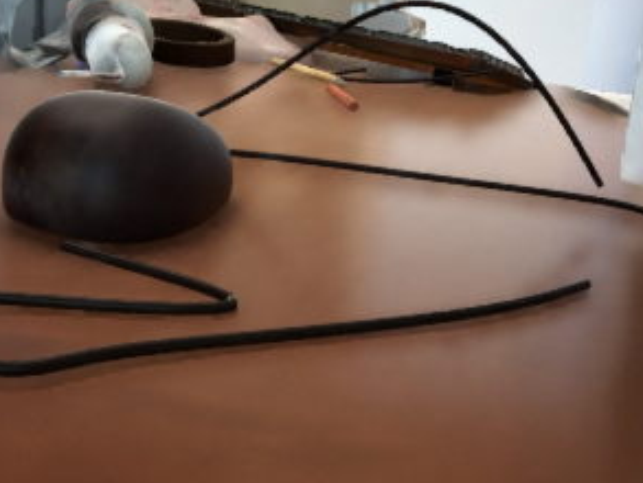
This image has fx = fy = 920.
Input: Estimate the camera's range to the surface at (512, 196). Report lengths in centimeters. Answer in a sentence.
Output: It's about 36.7 cm away.
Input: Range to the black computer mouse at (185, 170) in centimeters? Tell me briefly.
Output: Estimated at 24.9 cm.
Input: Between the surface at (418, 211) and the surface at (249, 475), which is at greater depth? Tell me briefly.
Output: The surface at (418, 211).
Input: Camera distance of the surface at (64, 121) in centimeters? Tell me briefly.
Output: Estimated at 23.6 cm.
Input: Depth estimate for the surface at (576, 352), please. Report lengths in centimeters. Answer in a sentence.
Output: The depth is 20.3 cm.
